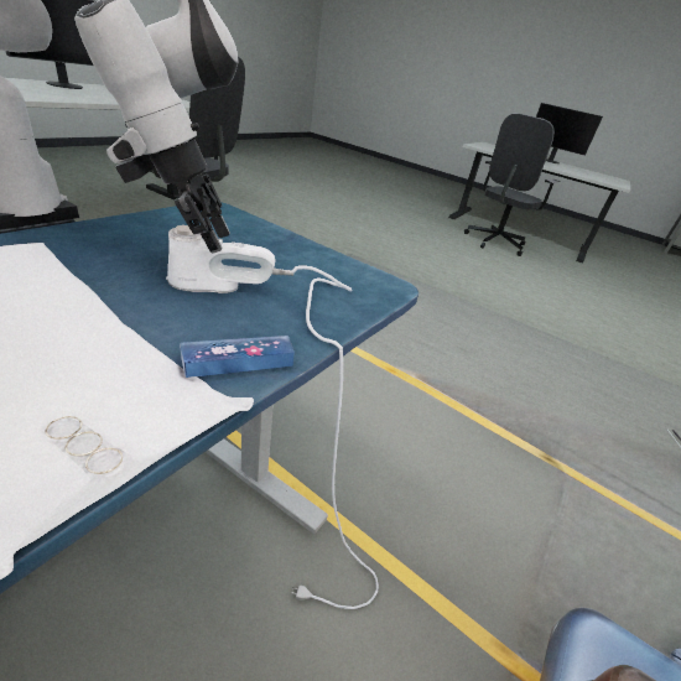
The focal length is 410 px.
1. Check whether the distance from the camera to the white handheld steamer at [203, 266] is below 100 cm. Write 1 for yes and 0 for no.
1
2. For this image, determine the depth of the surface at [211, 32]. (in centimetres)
Approximately 61.6 cm.
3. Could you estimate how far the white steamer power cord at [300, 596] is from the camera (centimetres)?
Somewhere near 107.9 cm.
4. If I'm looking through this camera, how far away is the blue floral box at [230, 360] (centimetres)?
Depth: 58.7 cm.
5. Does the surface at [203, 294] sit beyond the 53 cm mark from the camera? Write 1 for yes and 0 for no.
1
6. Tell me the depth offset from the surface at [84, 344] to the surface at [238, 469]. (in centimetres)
Just about 77.3 cm.
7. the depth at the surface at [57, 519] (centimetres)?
It's about 38.4 cm away.
